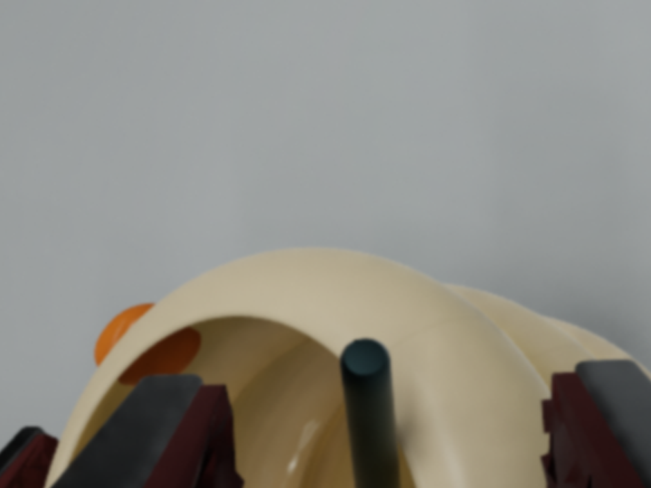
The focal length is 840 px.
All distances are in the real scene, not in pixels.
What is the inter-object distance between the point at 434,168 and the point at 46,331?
0.164m

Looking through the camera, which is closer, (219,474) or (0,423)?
(219,474)

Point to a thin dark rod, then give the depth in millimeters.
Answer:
(366, 369), 81 millimeters

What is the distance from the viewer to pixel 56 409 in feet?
0.988

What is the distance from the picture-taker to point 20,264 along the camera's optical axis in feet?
1.092

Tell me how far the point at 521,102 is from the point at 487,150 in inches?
0.61

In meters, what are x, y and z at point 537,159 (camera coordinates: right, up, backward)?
(0.055, 0.022, -0.213)

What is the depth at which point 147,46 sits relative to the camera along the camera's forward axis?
0.318m

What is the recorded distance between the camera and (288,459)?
7.62 inches

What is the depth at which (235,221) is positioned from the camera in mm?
271

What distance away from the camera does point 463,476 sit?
0.320 feet

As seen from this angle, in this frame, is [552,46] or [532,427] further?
[552,46]

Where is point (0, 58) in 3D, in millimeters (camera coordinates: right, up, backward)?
(-136, 78, -374)

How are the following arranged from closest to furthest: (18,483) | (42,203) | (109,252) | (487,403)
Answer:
(487,403)
(18,483)
(109,252)
(42,203)

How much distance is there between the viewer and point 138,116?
312 millimetres

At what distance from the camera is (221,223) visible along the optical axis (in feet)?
0.902

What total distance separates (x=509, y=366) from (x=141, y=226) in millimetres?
208

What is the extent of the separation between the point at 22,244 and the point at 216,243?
101mm
